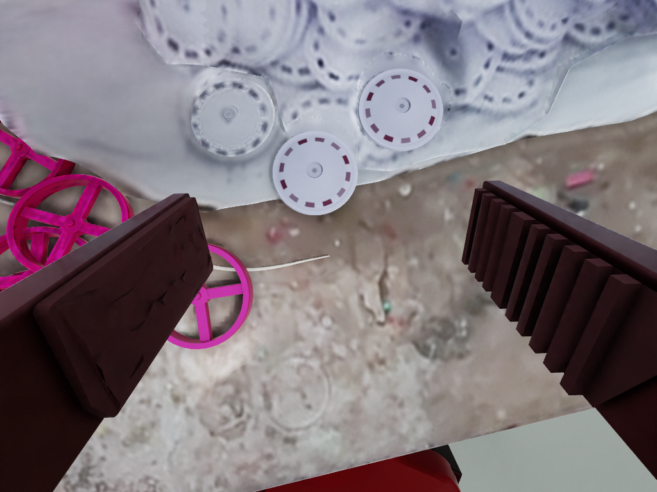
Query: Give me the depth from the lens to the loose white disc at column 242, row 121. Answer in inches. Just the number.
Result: 7
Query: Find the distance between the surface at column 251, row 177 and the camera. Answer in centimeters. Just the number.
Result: 18
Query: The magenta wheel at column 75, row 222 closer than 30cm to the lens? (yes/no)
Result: yes
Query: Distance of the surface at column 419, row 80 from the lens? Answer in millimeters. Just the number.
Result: 184
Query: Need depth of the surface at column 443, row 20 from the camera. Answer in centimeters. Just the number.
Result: 17
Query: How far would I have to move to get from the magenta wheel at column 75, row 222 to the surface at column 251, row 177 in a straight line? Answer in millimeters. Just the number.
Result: 107
